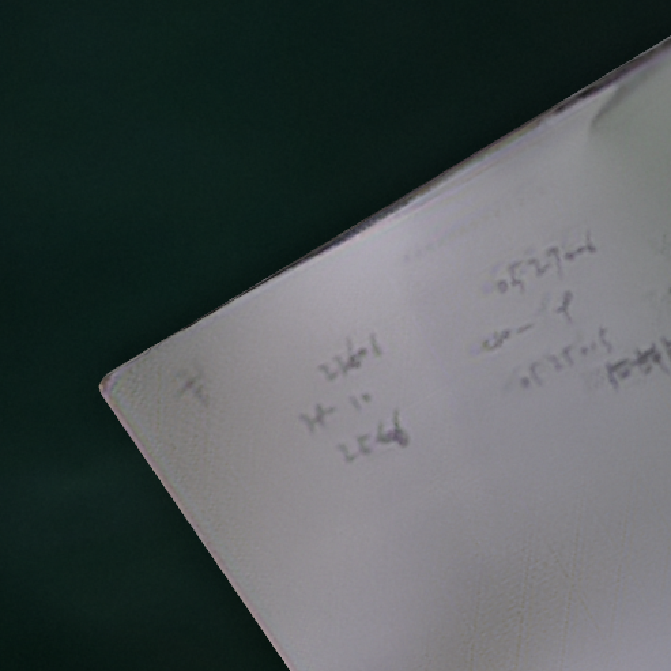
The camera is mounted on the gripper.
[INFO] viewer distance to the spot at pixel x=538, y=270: 9.2 inches
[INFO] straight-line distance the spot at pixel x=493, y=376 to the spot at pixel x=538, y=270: 0.8 inches
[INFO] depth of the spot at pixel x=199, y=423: 9.4 inches
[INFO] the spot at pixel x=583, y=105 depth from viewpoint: 8.9 inches
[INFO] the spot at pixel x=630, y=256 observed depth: 9.2 inches
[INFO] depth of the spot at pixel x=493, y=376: 9.4 inches
